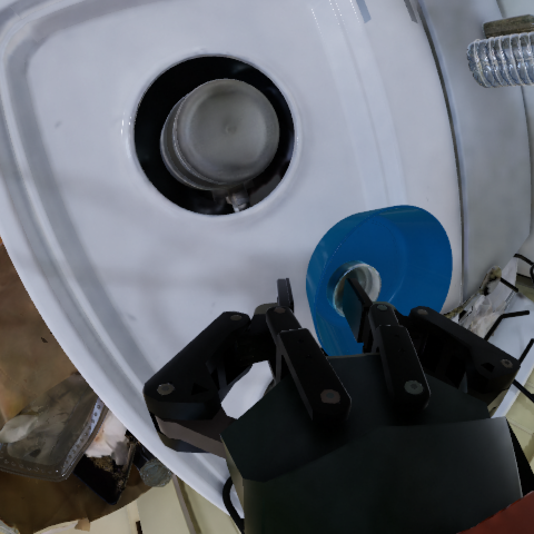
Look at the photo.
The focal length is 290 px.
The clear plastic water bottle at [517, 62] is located 29.0 cm from the end effector's fingertips.
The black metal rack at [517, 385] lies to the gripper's right.
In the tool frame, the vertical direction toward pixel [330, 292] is down.
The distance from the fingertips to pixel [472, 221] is 21.4 cm.
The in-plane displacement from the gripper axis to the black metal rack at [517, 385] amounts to 28.5 cm to the right and 15.6 cm down.
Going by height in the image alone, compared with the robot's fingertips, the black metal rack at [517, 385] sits lower.
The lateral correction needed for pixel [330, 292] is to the right.
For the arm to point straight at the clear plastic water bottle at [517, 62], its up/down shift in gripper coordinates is 20.0 cm up.
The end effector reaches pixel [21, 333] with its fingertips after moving 30.0 cm to the left, 7.3 cm down and 3.6 cm forward.
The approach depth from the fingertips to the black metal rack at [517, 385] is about 2.5 cm.
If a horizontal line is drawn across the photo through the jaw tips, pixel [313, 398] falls below it.
